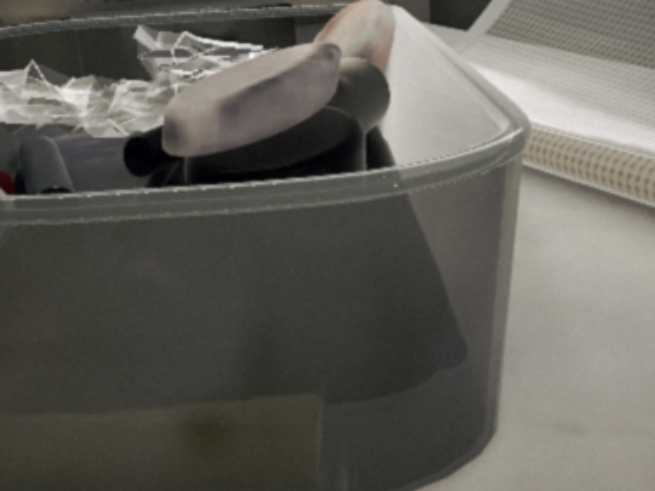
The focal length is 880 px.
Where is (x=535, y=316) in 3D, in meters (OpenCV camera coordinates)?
(0.040, 0.014, 0.172)

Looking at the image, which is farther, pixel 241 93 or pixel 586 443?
pixel 241 93

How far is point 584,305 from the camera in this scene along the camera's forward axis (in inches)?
6.91

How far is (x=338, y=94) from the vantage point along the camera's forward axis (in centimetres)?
22.0

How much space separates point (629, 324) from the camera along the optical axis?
0.167m

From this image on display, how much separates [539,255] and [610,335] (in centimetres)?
4.0

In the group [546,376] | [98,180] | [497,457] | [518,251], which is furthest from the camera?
[98,180]

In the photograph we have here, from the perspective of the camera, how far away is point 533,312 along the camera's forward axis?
174mm

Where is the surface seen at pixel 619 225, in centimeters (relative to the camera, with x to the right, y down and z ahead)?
(7.1, -0.5, 21.6)

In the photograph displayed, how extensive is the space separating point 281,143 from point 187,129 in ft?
0.076

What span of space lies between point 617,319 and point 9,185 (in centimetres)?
12.0

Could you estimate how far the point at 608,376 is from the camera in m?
0.150

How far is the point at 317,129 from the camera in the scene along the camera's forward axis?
0.188m

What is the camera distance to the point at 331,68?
0.578 feet

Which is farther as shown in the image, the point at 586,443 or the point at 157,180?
the point at 157,180

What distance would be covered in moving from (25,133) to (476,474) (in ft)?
0.683

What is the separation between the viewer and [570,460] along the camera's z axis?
128 millimetres
